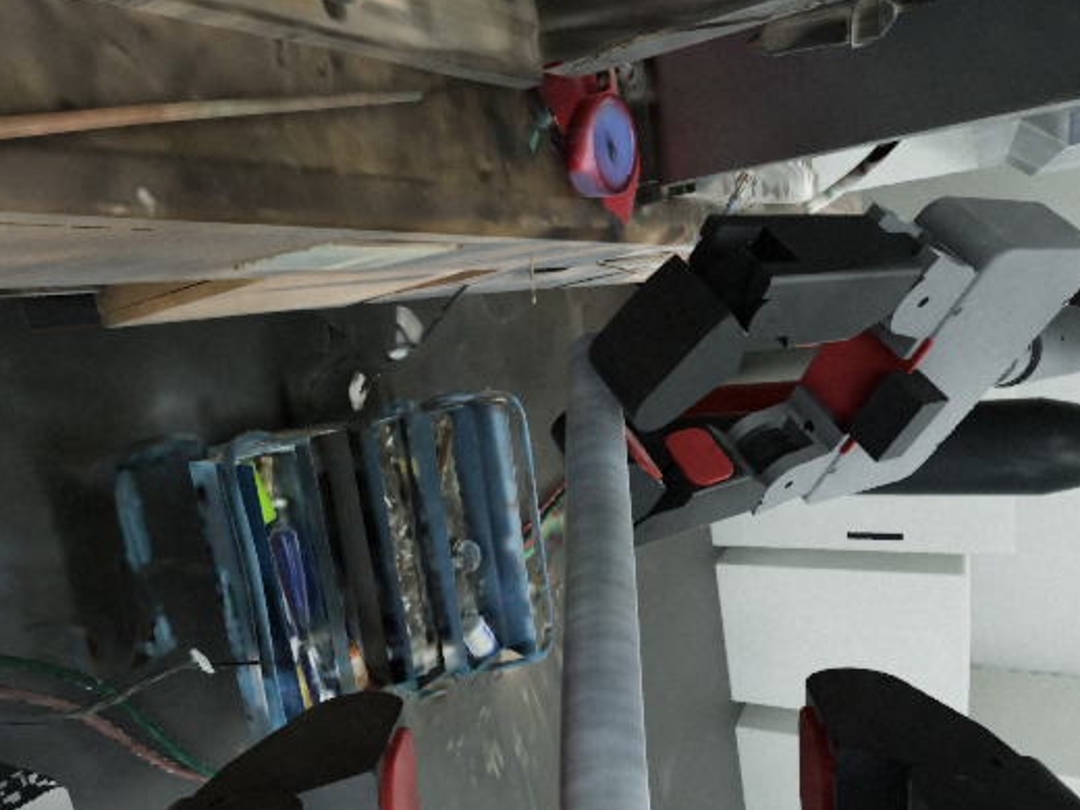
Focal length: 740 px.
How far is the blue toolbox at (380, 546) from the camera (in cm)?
110.3
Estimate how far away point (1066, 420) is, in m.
1.412
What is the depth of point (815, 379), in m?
0.411
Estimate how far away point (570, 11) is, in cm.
47.9
